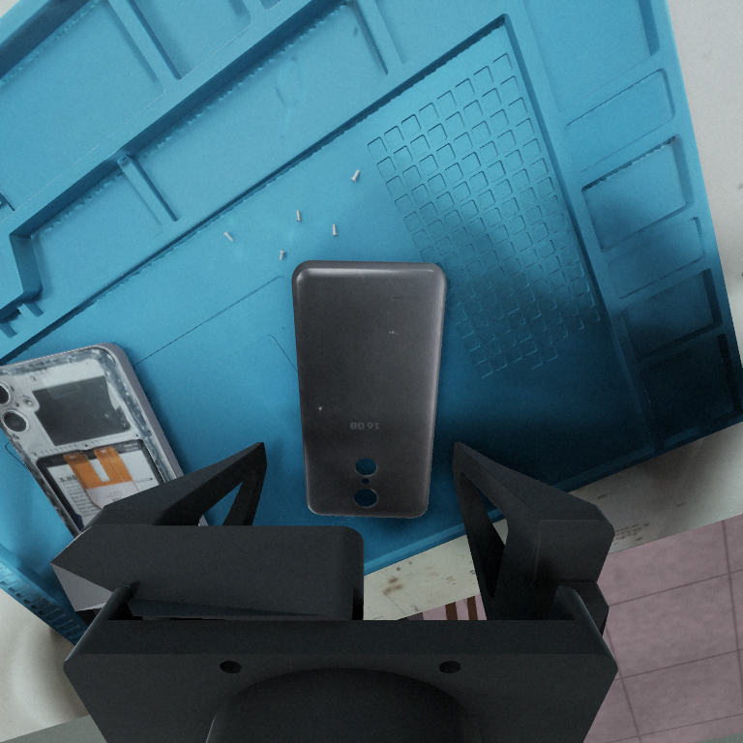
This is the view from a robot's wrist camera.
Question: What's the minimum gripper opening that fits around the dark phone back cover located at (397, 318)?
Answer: About 7.0 centimeters.

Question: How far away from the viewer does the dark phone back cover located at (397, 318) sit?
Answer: Roughly 16.5 centimeters.

